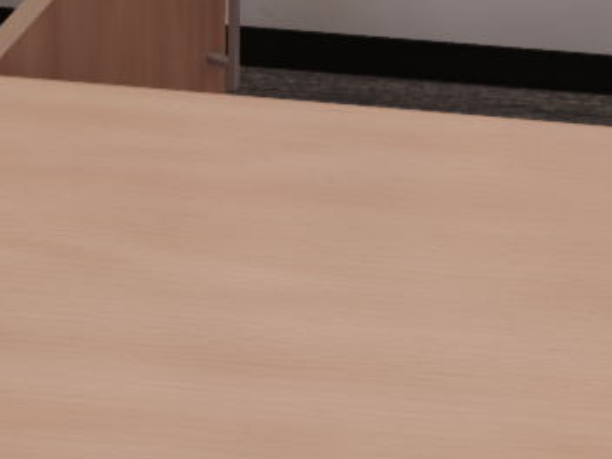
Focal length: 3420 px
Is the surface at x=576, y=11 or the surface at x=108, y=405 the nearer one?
The surface at x=108, y=405 is nearer the lens.
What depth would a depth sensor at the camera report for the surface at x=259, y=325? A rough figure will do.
Close to 2.2 meters.
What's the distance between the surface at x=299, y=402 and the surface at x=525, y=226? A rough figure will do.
They're about 0.2 meters apart.
